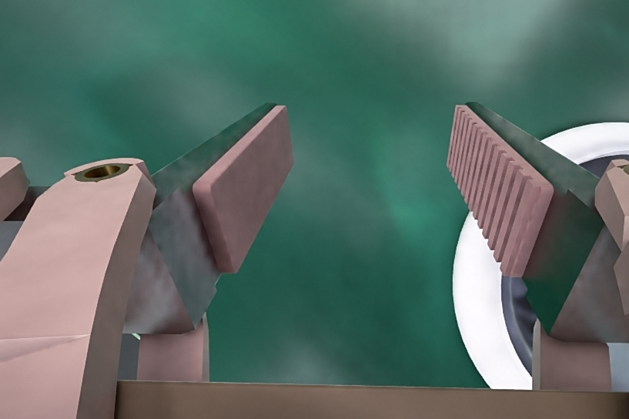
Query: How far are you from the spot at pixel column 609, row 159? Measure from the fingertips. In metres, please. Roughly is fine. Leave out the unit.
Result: 0.14
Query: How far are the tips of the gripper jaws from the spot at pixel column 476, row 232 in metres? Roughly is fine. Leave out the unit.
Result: 0.09
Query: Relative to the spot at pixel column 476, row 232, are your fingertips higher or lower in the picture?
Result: higher
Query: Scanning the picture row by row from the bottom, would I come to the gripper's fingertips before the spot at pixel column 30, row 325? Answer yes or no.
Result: no
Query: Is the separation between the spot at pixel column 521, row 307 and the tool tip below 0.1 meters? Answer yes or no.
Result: no
